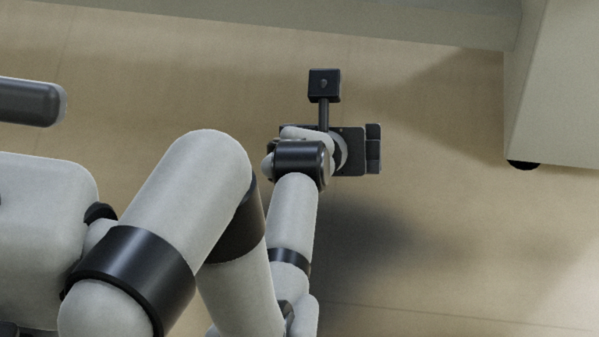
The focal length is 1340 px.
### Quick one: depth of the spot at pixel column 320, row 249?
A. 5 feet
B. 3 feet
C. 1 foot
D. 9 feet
D.

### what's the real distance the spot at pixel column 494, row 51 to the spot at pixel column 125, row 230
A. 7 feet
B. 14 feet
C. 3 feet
A.

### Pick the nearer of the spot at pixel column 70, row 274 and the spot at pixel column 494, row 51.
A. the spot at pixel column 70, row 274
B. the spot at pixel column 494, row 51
A.

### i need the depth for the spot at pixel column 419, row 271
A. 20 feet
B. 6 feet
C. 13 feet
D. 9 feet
D.

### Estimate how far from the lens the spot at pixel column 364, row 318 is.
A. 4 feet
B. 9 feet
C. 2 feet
B.

